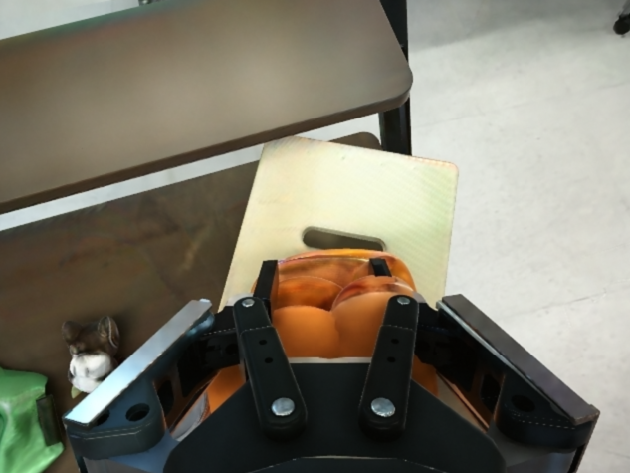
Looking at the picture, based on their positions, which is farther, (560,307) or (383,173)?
(560,307)

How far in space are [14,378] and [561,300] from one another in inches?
46.60

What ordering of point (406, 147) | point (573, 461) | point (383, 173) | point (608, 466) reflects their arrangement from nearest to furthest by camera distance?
point (573, 461), point (383, 173), point (406, 147), point (608, 466)

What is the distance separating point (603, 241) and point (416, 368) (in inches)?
48.97

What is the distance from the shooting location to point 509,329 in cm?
105.6

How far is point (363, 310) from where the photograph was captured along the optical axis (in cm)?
15.8

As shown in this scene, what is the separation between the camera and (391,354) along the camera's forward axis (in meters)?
0.119

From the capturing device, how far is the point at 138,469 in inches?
3.95

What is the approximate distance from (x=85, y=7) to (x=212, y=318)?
1692 mm

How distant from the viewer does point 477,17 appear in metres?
1.363

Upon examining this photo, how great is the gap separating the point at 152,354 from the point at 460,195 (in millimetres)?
1161

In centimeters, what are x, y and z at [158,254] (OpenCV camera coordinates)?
(-15.5, 1.8, 39.5)

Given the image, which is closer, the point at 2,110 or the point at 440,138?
the point at 2,110

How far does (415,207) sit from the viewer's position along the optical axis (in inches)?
11.22

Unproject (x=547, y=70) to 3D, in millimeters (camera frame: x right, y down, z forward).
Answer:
(759, -542, 1296)

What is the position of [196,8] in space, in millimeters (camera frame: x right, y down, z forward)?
(-97, -187, 325)

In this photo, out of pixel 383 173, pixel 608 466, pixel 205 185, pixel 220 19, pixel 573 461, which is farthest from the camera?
pixel 608 466

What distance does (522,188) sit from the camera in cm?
117.4

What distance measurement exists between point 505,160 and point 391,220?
1.078 metres

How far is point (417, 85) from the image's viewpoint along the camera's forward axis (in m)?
1.285

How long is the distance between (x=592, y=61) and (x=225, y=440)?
64.85 inches

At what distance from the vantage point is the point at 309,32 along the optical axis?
1.031 ft

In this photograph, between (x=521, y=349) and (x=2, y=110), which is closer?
(x=521, y=349)
